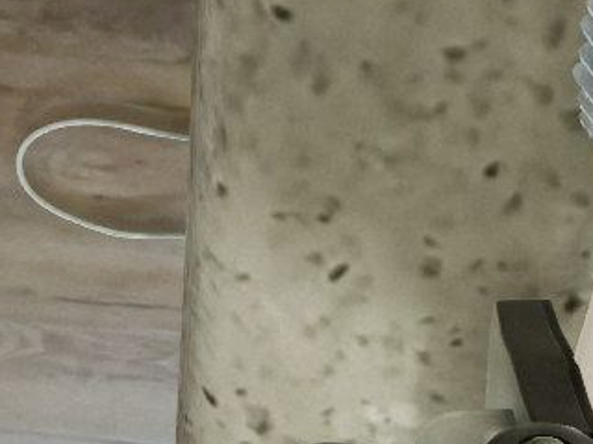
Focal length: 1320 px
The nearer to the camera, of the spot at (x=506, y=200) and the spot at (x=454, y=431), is the spot at (x=454, y=431).
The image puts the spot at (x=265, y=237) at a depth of 18.2 centimeters.
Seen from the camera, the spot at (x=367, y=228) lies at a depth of 18.0 centimeters.
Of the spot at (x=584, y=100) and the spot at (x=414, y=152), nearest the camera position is the spot at (x=584, y=100).
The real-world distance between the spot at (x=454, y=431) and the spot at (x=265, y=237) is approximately 5.0 centimeters.
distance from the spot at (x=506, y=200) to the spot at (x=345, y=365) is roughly 3.9 centimeters
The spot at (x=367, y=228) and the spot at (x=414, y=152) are 1.5 centimeters apart.
